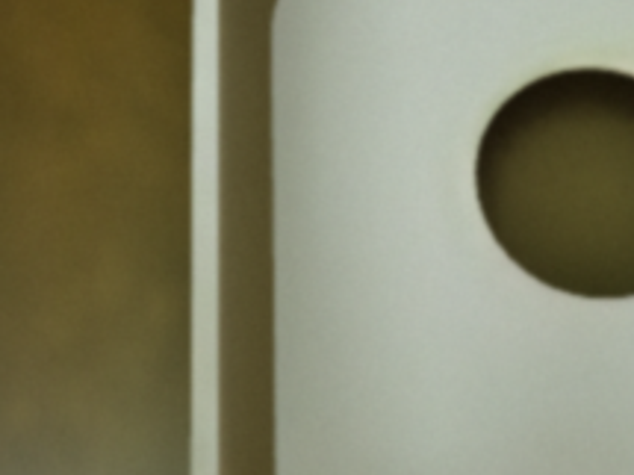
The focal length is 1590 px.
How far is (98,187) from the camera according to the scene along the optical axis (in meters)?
0.241

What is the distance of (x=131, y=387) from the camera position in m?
0.232

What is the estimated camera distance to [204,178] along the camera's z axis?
0.405 ft

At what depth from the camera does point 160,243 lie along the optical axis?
239 mm

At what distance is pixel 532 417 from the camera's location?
8.13 inches

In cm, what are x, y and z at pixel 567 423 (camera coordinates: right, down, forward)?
(3.2, 2.4, 20.7)

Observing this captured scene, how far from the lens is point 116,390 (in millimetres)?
232

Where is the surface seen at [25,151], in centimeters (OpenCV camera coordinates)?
(-4.5, -1.3, 24.2)

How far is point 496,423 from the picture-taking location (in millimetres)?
206

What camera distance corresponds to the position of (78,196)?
0.240m

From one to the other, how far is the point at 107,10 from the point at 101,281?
1.74 inches

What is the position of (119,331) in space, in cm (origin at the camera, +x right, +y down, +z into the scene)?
(-2.9, 1.4, 23.4)

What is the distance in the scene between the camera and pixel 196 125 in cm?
12.5
